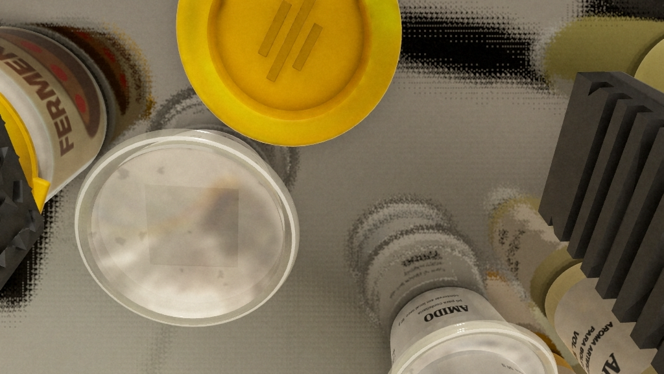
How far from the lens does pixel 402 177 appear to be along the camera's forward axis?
0.194 m

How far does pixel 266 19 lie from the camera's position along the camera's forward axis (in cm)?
11.3

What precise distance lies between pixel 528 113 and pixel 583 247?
13.1 cm

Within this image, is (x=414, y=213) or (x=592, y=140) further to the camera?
(x=414, y=213)

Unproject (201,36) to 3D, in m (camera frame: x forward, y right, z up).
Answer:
(0.110, -0.030, 0.035)

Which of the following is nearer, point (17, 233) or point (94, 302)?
point (17, 233)

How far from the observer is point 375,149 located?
0.188 metres

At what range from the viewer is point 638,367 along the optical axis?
0.164m

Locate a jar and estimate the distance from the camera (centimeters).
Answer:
(54, 123), 13.6 centimeters

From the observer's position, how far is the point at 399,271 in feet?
0.693

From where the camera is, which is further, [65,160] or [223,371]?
[223,371]

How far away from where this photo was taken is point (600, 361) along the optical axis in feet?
0.589

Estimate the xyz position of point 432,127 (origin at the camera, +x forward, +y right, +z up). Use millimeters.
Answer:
(187, 40, 23)

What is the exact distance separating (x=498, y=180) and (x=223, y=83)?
0.128 metres

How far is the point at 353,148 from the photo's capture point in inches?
7.39

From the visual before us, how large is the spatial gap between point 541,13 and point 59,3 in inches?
6.65

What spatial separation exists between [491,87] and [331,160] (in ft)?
0.222

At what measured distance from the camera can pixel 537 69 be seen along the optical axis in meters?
0.180
